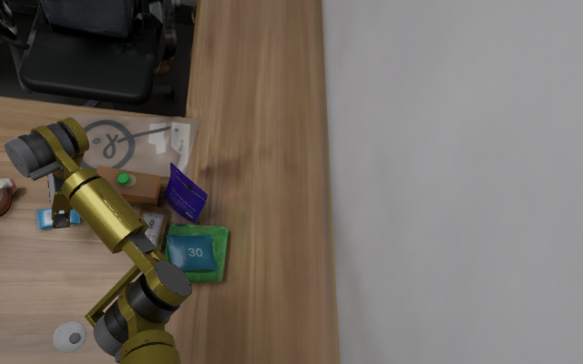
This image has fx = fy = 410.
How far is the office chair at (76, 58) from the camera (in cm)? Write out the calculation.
Real size ≈ 55.4 cm
Edges: (21, 62), (174, 53)
Size in the image = sqrt((174 - 21)^2 + (62 - 53)^2) = 153 px
Depth = focal length * real size / size in the image = 410 * 55.4 / 153 = 148.5 cm
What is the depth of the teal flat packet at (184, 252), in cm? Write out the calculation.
Real size ≈ 10.7 cm
Edges: (169, 252), (212, 252)
Size in the image = 212 - 169 = 43 px
Depth = focal length * real size / size in the image = 410 * 10.7 / 43 = 102.0 cm
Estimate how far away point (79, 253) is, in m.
1.001
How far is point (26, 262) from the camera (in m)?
0.965
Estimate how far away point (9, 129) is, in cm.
106.6
